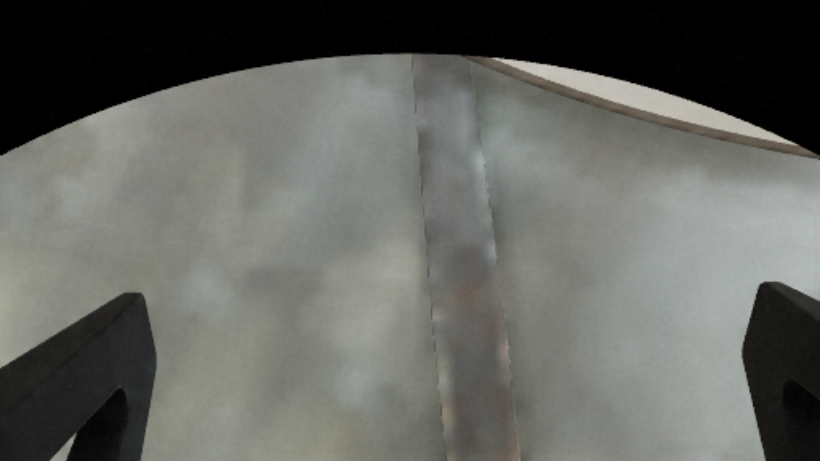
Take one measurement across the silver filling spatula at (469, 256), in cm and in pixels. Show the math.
Actual size: about 1.5 cm
Edge pixels: (427, 261), (496, 254)
Size in the image = sqrt((496 - 427)^2 + (261 - 254)^2) = 69 px
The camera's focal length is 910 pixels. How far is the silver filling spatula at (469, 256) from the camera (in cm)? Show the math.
Distance from the camera = focal length * actual size / size in the image = 910 * 1.5 / 69 = 19.8 cm
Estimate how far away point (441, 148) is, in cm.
19.5
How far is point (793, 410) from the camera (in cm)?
12.3
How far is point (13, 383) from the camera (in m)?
0.099
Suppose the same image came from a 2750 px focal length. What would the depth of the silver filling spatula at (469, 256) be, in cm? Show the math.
Distance from the camera = focal length * actual size / size in the image = 2750 * 1.5 / 69 = 59.8 cm
